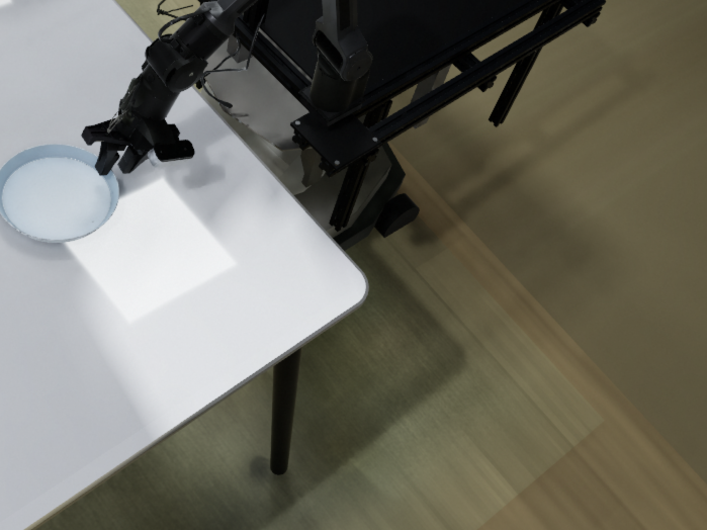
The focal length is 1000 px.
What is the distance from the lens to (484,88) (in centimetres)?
199.8

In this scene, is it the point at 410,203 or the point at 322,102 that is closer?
the point at 322,102

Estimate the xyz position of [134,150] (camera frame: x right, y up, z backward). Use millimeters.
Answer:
(-336, 176, -1555)

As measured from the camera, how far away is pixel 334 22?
1.56 metres

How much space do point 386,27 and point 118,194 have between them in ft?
2.35

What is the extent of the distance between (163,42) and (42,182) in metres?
0.31

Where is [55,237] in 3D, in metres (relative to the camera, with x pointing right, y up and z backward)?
(-0.441, 0.041, -1.506)

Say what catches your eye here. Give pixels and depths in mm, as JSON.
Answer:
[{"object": "light blue plate", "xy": [25, 186], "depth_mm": 1543}]

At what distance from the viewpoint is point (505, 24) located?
203.9 cm

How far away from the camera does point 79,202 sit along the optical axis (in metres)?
1.55

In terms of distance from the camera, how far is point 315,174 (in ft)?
7.24

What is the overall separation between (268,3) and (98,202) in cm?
61.8

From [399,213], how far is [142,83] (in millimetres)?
1164

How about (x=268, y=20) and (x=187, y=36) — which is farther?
(x=268, y=20)

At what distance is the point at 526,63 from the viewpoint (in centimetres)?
237.5

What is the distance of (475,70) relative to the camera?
6.400 feet

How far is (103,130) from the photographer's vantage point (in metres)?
1.48

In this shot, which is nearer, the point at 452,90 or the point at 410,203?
the point at 452,90
